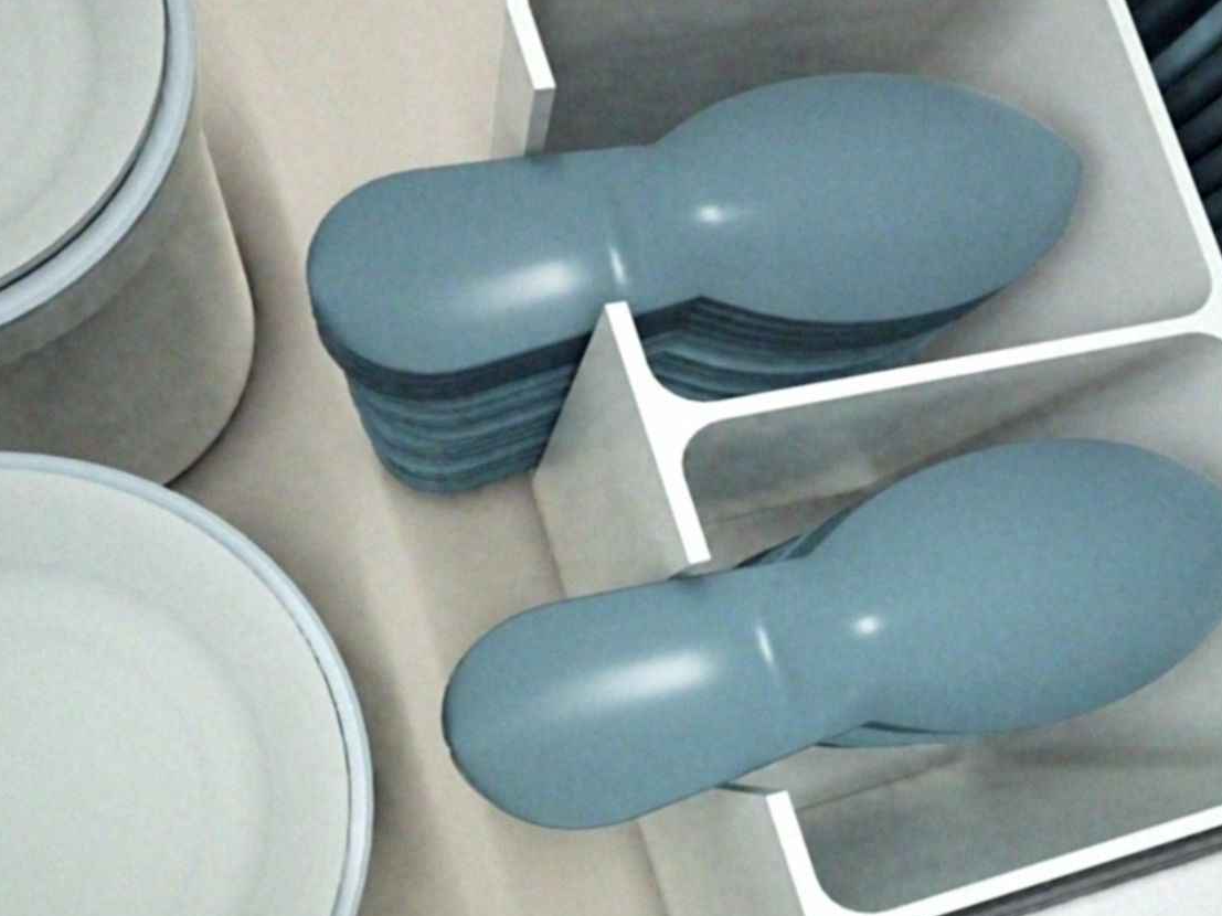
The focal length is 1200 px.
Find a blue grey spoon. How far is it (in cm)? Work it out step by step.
Position in the image: (837, 201)
Endpoints: (305, 264), (1081, 170)
Apparent size = √((1081 − 305)² + (264 − 170)²) = 782 px
True size ≈ 14.7 cm
Distance = focal length × true size ÷ apparent size = 1200 × 14.7 ÷ 782 = 22.6 cm
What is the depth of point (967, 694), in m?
0.204
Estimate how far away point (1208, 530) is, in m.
0.216
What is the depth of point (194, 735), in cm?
18.6
